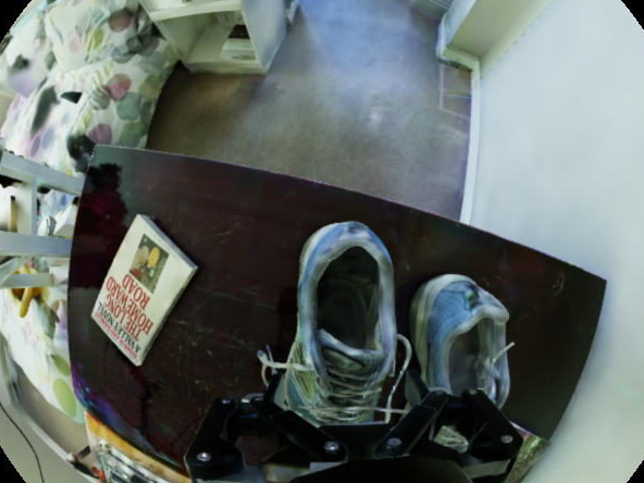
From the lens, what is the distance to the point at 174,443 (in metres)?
0.279

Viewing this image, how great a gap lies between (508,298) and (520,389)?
0.155 m

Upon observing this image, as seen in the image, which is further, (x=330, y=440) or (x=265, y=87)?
(x=265, y=87)

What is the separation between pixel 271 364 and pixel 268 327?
0.085 metres

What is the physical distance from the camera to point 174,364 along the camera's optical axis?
0.929 ft

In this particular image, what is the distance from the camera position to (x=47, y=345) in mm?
672

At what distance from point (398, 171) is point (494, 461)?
110.4 cm

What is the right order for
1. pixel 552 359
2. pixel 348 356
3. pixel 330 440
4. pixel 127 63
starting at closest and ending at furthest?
1. pixel 330 440
2. pixel 348 356
3. pixel 552 359
4. pixel 127 63

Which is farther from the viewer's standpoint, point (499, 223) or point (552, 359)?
point (499, 223)

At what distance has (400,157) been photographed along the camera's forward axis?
1067 mm

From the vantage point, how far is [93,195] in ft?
0.970

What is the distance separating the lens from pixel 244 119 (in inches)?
42.81

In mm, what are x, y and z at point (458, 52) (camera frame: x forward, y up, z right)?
(1007, 994, 710)

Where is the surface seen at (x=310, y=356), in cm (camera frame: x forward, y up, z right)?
(17.5, -8.1, -0.8)

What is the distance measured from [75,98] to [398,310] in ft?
4.720

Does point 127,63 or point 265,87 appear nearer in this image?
point 127,63

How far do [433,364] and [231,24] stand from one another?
1.548 meters

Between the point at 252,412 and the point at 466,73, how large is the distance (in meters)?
1.600

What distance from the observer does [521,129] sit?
67.2 centimetres

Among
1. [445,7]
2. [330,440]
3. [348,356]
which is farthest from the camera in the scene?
[445,7]

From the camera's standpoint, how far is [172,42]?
2.751ft

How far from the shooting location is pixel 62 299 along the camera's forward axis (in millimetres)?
699

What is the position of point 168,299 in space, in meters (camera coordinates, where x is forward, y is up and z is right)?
(0.272, -0.068, -0.183)
